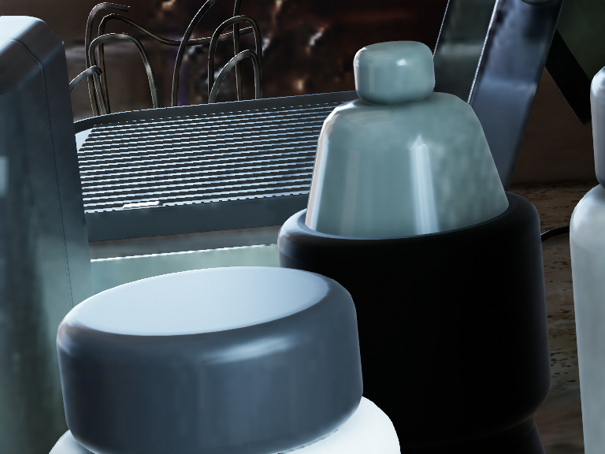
camera-to-wire rack at (90, 72) distance ... 5ft
the surface at (594, 16) depth (from camera) ... 3ft
the surface at (516, 254) camera range ... 2ft
distance from the surface at (516, 254) to the surface at (465, 50) ... 3ft
closer one (the surface at (327, 342), the surface at (171, 37)) ... The surface at (327, 342)
farther target (the surface at (158, 437), the surface at (465, 50)) ... The surface at (465, 50)
